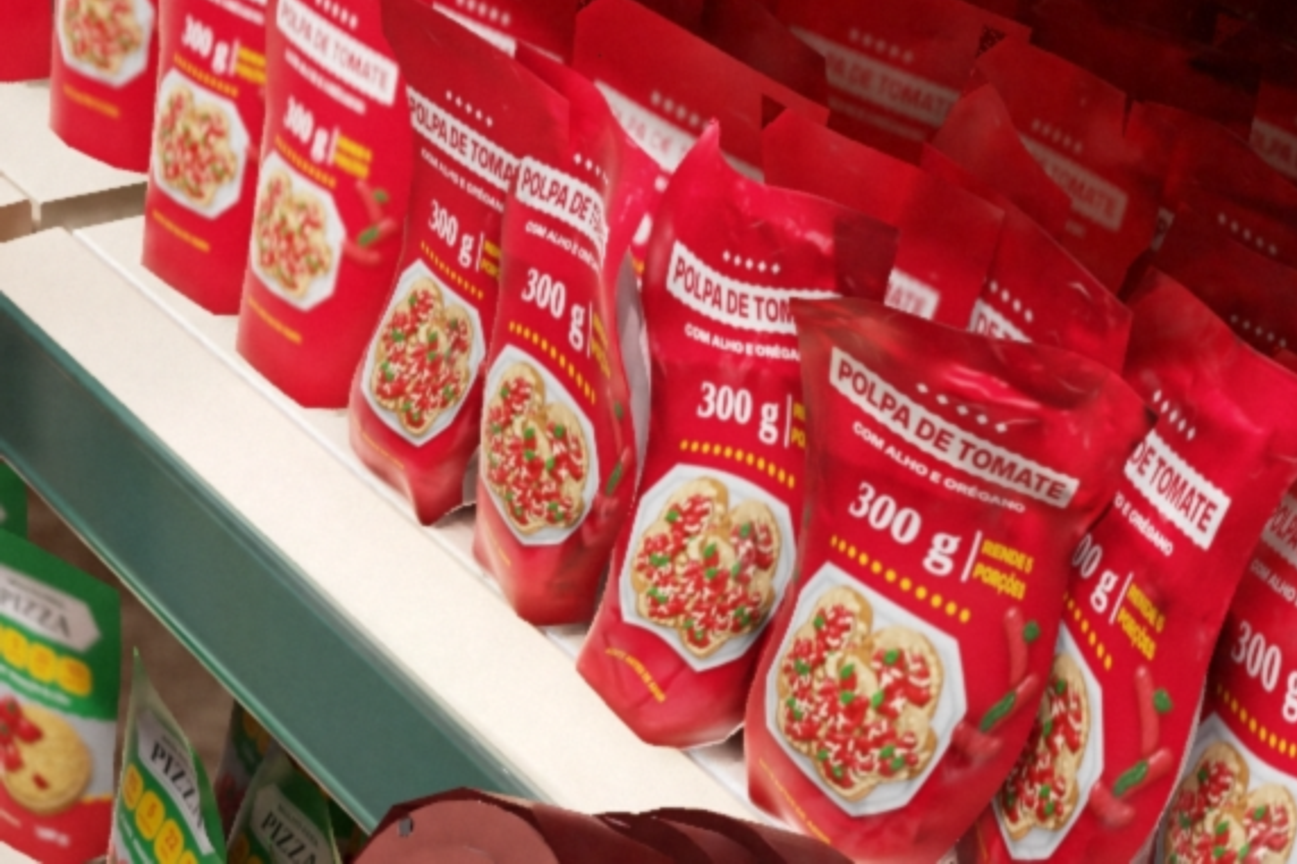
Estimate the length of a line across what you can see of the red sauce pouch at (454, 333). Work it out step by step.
Physical size ~ 16.6 cm
Edges: (441, 516), (476, 34)
Apparent size = sqrt((476 - 441)**2 + (516 - 34)**2) = 483 px
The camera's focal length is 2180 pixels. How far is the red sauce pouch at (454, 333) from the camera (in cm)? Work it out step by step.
Depth = focal length * physical size / apparent size = 2180 * 16.6 / 483 = 74.9 cm
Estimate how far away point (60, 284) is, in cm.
87.0
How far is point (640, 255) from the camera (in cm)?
75.0
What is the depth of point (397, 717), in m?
0.69
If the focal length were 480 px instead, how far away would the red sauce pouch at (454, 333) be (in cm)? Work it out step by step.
Depth = focal length * physical size / apparent size = 480 * 16.6 / 483 = 16.5 cm
